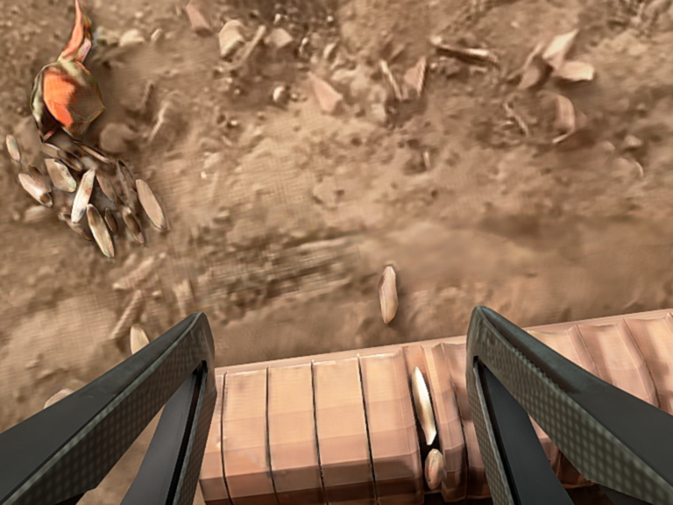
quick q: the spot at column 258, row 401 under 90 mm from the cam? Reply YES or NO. NO
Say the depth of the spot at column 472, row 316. 97 mm
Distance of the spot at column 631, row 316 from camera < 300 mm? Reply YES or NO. YES
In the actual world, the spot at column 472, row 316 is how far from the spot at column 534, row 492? 38 mm
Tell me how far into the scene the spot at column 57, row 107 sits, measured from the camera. 172 mm
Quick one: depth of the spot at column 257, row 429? 165 mm
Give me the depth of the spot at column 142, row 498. 77 mm
